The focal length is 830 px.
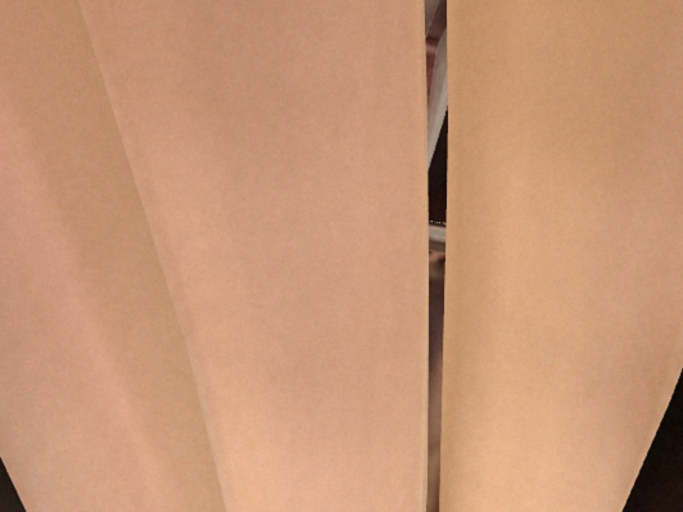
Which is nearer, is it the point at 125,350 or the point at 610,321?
the point at 610,321

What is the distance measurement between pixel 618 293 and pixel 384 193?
1.5 centimetres

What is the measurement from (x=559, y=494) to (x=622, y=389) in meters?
0.014

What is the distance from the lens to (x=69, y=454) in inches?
2.64

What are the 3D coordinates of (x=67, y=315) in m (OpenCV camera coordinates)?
(-0.020, 0.004, 0.062)

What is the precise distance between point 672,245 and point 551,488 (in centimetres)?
2.7

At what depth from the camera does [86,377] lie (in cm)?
6.6

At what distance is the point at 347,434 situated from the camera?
60mm

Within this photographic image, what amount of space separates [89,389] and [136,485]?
0.015 meters

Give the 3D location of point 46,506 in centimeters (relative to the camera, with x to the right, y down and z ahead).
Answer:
(-2.4, 2.1, 6.9)

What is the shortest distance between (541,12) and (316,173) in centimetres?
1.4

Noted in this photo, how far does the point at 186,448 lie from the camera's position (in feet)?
0.288

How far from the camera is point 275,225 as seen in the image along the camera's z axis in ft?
0.150

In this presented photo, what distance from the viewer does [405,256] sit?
5.2 cm

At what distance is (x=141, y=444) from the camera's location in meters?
0.077

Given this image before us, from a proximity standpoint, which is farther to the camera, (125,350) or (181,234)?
(125,350)

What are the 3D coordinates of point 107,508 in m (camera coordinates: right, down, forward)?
(-0.021, 0.022, 0.074)

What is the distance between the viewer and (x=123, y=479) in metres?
0.074

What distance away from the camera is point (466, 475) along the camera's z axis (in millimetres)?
72

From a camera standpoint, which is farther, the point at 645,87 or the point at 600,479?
the point at 600,479
